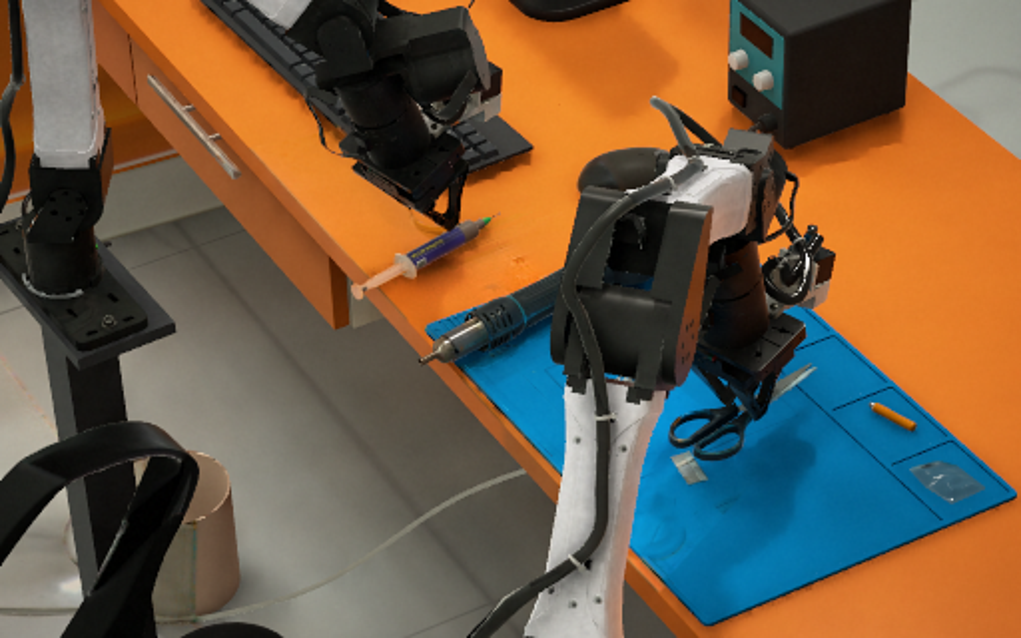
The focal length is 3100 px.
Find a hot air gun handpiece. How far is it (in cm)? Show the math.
Pixel: (503, 316)
Edge pixels: (498, 297), (517, 334)
Apparent size = sqrt((517 - 498)^2 + (334 - 297)^2) = 42 px
Actual size: about 3.6 cm
Depth = focal length * actual size / apparent size = 3100 * 3.6 / 42 = 265.7 cm
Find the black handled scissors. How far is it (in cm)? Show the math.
Pixel: (726, 423)
Edge pixels: (670, 442), (745, 428)
Apparent size = sqrt((745 - 670)^2 + (442 - 428)^2) = 76 px
Actual size: about 6.4 cm
Depth = focal length * actual size / apparent size = 3100 * 6.4 / 76 = 261.1 cm
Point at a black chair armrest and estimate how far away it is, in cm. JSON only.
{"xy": [140, 551], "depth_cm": 279.5}
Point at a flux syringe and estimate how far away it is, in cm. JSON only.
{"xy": [421, 256], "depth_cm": 276.6}
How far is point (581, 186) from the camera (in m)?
2.850
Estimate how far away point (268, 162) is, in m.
2.920
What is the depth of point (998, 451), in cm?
255.6
